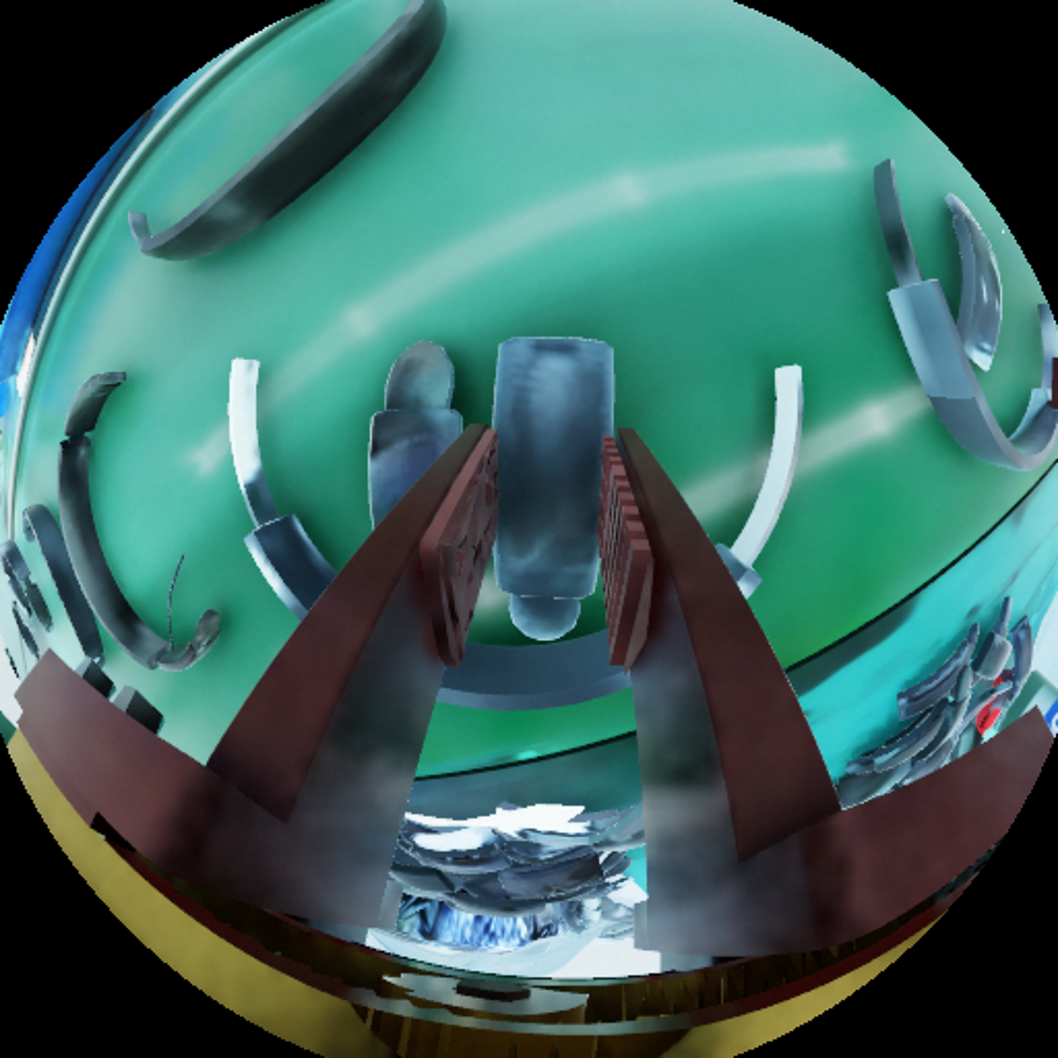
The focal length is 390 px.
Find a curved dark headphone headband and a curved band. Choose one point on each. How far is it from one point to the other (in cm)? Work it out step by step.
Curved dark headphone headband: pixel (257, 193), depth: about 7.4 cm
Curved band: pixel (544, 589), depth: about 8.7 cm
Gap in the image plane: about 16.0 cm
Depth gap = 8.7 - 7.4 = 1.3 cm
Total distance = sqrt(gap in the image plane^2 + depth gap^2) = sqrt(16.0^2 + 1.3^2) = 16.1 cm
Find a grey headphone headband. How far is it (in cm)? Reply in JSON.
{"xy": [953, 412], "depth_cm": 7.9}
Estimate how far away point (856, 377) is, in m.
0.095
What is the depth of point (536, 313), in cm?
10.2
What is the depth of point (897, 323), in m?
0.085
